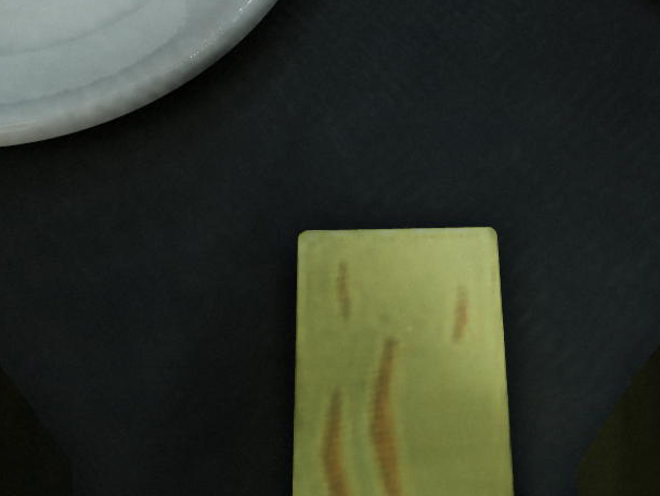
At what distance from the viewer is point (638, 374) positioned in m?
0.078

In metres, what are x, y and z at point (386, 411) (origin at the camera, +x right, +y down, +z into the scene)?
(0.007, 0.019, 0.104)

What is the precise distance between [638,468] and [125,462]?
6.6cm

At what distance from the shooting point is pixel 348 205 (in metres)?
0.127

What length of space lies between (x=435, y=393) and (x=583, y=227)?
0.036m

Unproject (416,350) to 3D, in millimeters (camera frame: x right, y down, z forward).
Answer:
(10, 12, 107)

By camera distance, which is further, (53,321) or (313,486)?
(53,321)

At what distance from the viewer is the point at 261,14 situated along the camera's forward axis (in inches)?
5.06

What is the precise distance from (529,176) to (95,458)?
70 mm

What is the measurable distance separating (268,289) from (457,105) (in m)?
0.039

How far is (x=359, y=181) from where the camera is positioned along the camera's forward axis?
12.8 cm

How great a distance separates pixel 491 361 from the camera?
0.106 metres

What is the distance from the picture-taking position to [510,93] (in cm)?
13.2

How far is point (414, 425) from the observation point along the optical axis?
103 millimetres

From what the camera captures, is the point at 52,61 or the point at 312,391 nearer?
the point at 312,391

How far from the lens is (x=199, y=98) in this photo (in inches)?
5.31

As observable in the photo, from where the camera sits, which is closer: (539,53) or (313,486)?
(313,486)
